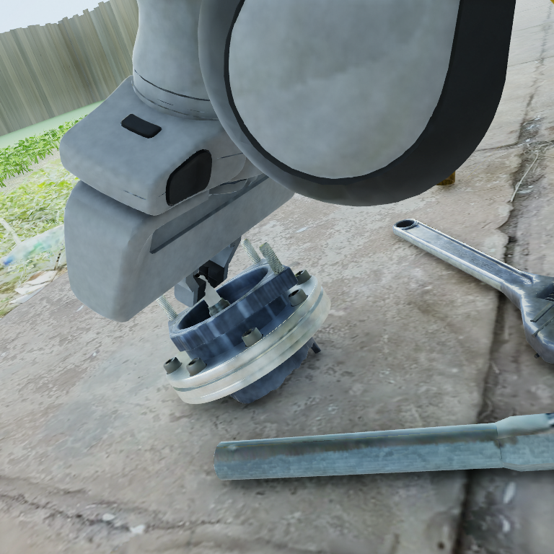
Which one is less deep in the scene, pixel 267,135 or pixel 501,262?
pixel 267,135

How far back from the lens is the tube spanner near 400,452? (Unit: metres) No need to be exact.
0.28

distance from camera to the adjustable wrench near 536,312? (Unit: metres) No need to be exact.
0.35

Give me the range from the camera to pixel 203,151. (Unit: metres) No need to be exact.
0.26

